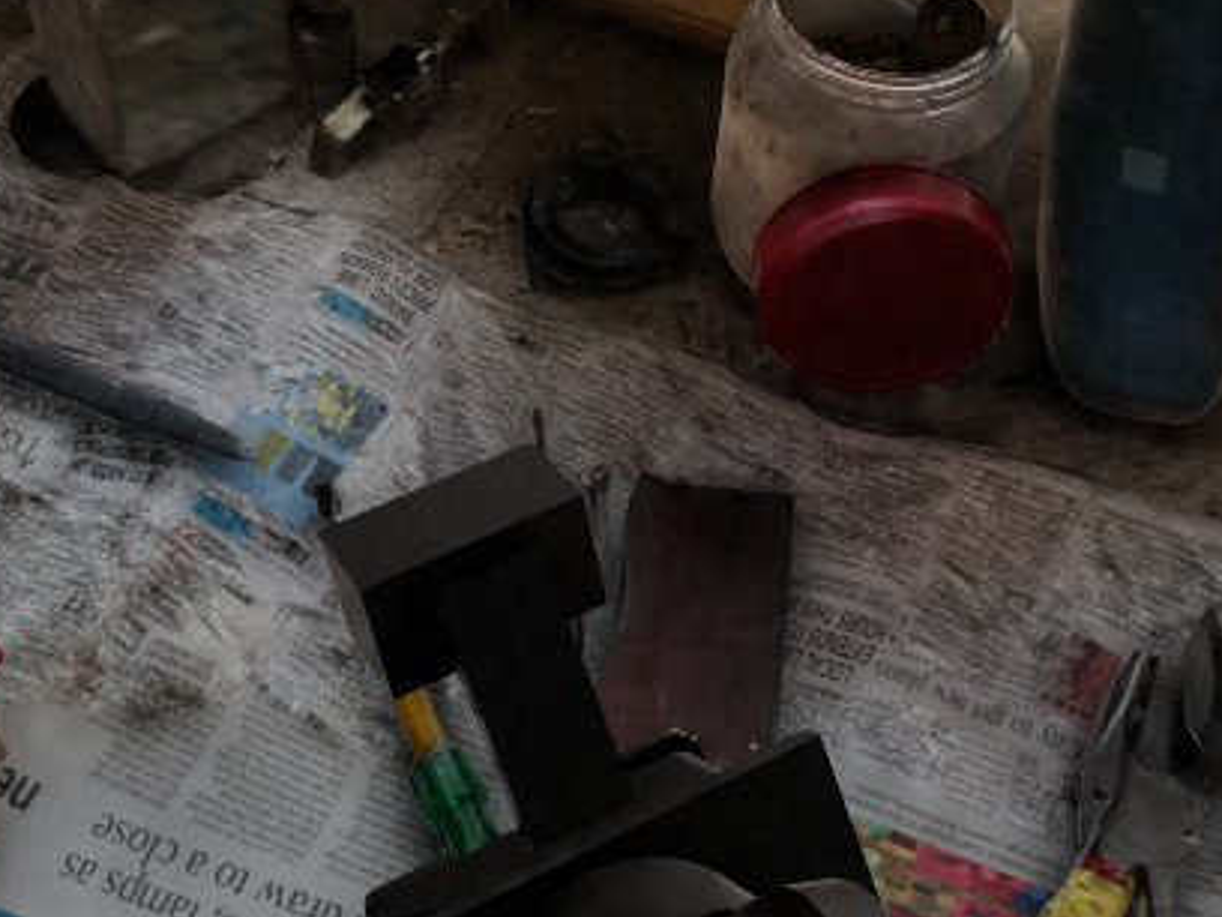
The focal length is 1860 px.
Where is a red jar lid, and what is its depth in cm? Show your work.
Position in the image: (867, 289)
Edge pixels: (752, 277), (1011, 277)
Span in the image = 1011 - 752 = 259 px
Physical span ≈ 7.4 cm
Distance from the camera = focal length × physical span / span in the image = 1860 × 7.4 / 259 = 53.1 cm
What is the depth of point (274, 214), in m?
0.622
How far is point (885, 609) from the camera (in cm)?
54.2
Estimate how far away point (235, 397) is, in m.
0.579
